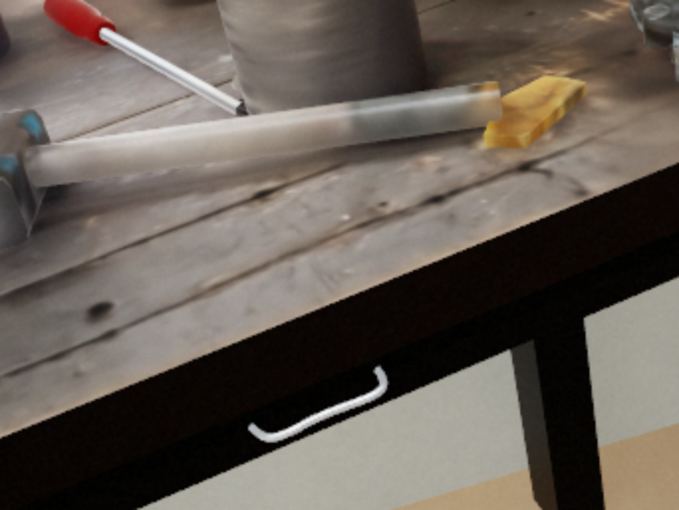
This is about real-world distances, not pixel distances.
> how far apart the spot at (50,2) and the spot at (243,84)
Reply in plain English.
The Euclidean distance from the spot at (50,2) to the spot at (243,84) measures 0.275 m.
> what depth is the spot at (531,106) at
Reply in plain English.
The spot at (531,106) appears at a camera distance of 0.571 m.
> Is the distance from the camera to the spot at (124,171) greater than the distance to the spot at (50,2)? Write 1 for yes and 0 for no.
0
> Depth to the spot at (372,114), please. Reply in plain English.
Relative to the camera, the spot at (372,114) sits at a depth of 0.565 m.
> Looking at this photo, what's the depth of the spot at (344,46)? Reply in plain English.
Measured from the camera, the spot at (344,46) is 0.582 m away.
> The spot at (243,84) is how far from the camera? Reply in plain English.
From the viewpoint of this photo, the spot at (243,84) is 0.627 m away.
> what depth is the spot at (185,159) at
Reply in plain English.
Looking through the camera, the spot at (185,159) is about 0.576 m away.
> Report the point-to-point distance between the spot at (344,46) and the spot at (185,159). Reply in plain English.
The straight-line distance between the spot at (344,46) and the spot at (185,159) is 0.105 m.
